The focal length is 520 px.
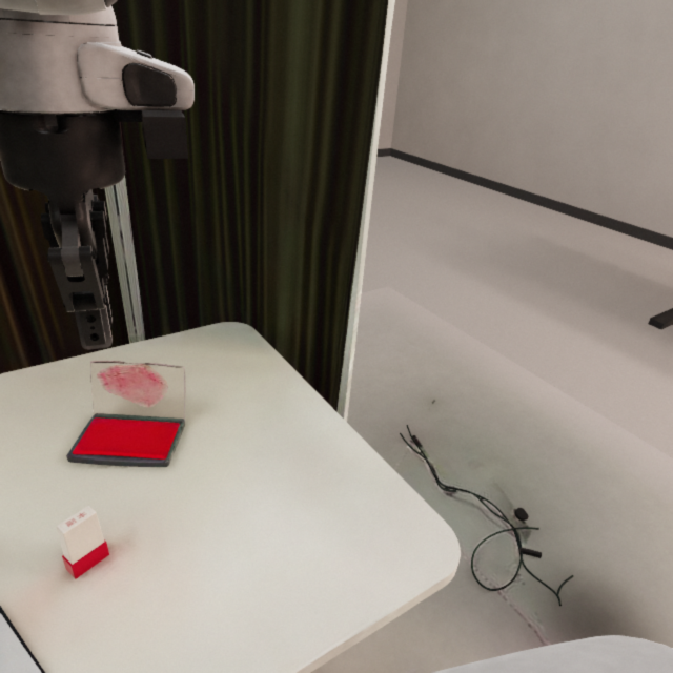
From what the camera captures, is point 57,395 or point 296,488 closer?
point 296,488

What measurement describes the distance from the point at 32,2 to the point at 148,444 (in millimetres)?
529

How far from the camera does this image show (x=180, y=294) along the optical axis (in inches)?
40.90

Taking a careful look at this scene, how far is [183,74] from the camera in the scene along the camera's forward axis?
0.328m

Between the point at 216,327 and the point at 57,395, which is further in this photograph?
the point at 216,327

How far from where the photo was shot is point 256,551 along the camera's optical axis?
0.552 metres

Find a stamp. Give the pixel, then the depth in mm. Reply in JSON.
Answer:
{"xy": [80, 529], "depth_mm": 496}

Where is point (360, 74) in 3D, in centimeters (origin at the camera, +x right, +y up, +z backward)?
(3.4, 38.2, -76.1)

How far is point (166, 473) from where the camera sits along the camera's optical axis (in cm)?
63.7

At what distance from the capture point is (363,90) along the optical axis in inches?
30.50

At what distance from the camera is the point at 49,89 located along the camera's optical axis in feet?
0.977

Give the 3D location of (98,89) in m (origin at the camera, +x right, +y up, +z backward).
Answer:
(-0.141, 0.146, -0.310)

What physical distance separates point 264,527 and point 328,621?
0.416 feet

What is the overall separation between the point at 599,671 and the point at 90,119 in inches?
14.19

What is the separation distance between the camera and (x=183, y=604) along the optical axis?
0.497m

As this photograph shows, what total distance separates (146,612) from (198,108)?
0.725 metres

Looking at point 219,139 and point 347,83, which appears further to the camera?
point 219,139

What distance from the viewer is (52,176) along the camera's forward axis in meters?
0.325
